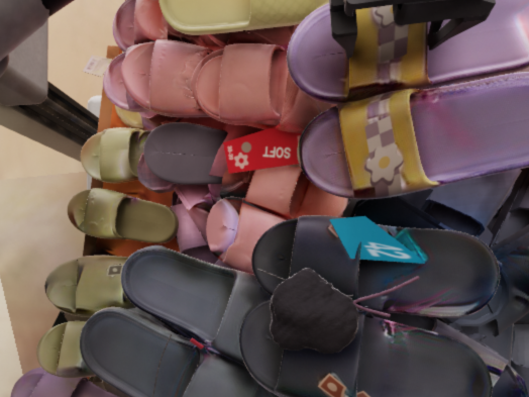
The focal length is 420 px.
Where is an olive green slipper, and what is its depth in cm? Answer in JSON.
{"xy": [122, 212], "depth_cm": 75.9}
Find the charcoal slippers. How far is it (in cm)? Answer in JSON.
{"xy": [420, 359], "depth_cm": 43.6}
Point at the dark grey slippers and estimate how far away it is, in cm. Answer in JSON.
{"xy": [164, 369], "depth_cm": 52.0}
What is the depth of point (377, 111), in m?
0.400
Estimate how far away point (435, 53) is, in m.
0.412
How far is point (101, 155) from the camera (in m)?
0.759
